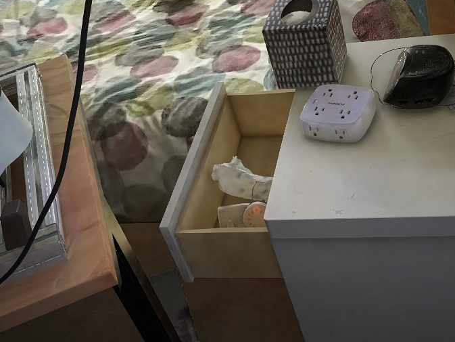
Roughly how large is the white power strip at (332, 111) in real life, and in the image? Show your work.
Real size ≈ 11.5 cm
Edges: (303, 109), (373, 116)
Apparent size = √((373 − 303)² + (116 − 109)²) = 70 px
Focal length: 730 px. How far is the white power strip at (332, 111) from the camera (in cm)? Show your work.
Distance = focal length × real size / apparent size = 730 × 11.5 / 70 = 119.9 cm
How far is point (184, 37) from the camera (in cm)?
213.4
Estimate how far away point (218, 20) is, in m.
2.13
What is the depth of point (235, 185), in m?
1.36
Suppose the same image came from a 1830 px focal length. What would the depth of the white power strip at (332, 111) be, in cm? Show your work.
Distance = focal length × real size / apparent size = 1830 × 11.5 / 70 = 300.6 cm
